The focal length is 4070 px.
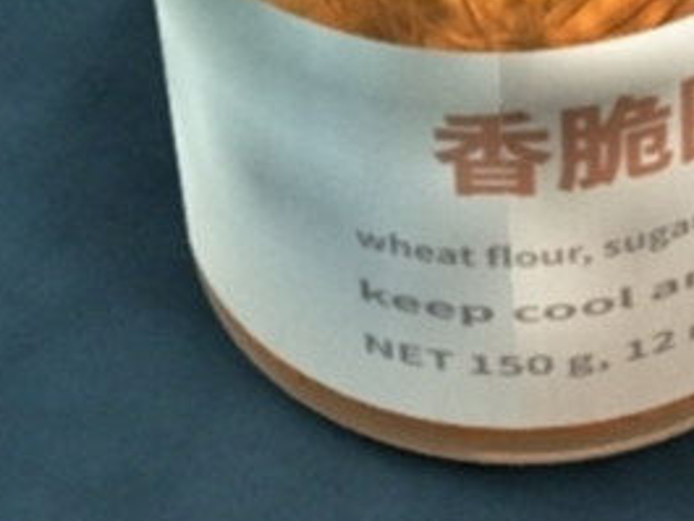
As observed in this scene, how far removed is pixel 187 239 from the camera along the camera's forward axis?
48.0cm

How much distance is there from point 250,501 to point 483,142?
63 millimetres

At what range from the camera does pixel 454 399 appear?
44.1 cm

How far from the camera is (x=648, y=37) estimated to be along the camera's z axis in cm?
40.2

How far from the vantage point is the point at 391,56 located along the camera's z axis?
403 millimetres

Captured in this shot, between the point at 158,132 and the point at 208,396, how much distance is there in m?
0.043

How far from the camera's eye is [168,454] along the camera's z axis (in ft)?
1.505

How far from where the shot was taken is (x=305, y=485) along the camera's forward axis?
454 mm

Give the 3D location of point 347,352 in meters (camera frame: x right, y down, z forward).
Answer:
(0.000, 0.010, 0.442)

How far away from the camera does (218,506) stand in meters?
0.453

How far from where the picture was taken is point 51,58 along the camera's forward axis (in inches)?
19.76

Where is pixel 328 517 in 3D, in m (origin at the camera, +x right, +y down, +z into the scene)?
(-0.002, 0.028, 0.451)

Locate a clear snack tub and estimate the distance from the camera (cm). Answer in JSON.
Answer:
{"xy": [551, 82], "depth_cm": 40.4}
